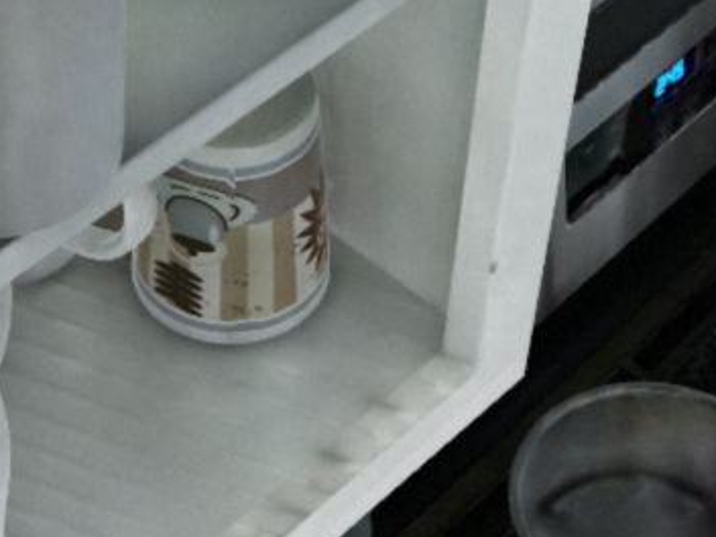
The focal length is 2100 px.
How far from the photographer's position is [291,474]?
2.874 ft

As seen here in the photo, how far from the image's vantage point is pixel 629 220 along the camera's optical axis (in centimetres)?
148.9

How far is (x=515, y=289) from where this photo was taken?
896 mm

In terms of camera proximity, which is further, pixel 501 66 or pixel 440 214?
pixel 440 214

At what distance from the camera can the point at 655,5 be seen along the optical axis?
4.676 feet

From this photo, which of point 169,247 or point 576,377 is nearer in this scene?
point 169,247

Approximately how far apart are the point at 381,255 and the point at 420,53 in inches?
5.21

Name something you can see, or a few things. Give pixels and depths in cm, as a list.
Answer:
- stove grates (594, 369): 153.3 cm

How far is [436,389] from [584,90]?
50.2cm

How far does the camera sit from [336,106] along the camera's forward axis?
90.5cm

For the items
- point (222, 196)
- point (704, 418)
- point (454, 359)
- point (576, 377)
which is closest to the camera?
point (222, 196)

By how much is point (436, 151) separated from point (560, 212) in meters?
0.545

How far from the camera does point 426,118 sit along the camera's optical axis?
86.4cm

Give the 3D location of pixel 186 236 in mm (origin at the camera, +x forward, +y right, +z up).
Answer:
(876, -72, 13)

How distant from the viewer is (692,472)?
1442mm

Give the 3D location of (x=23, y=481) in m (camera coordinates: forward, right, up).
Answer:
(0.867, -0.139, -0.088)

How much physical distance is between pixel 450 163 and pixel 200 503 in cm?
17.4

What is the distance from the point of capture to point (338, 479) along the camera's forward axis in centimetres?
87.6
